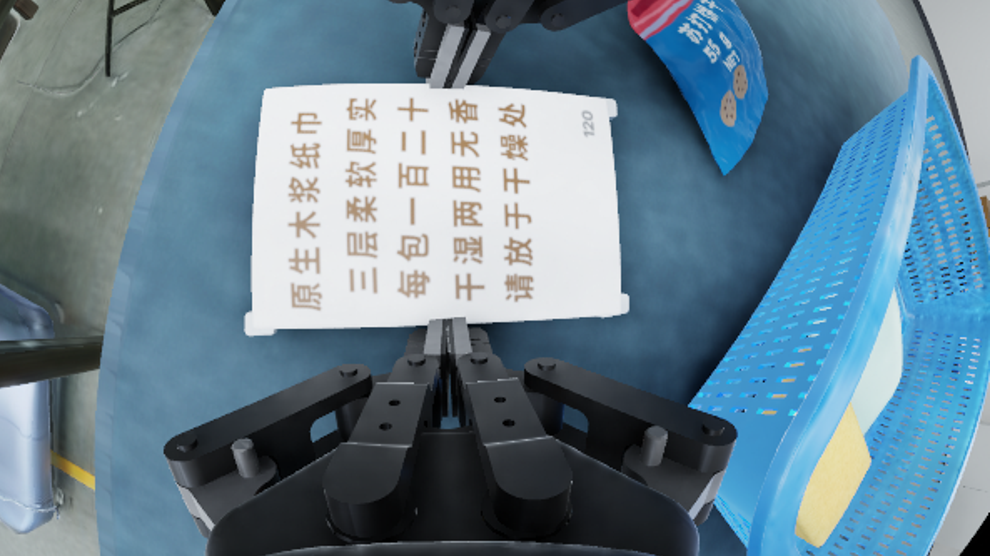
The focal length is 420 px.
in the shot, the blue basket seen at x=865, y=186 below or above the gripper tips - Above.
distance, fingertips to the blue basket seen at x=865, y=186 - 237 mm.
